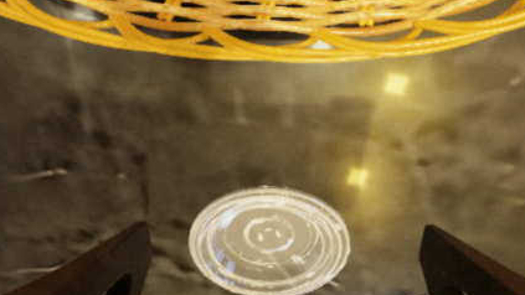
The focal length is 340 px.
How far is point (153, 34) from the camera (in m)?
0.147
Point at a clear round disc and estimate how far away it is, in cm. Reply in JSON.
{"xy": [251, 250], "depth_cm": 21.1}
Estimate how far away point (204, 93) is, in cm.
16.1
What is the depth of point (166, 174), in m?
0.185
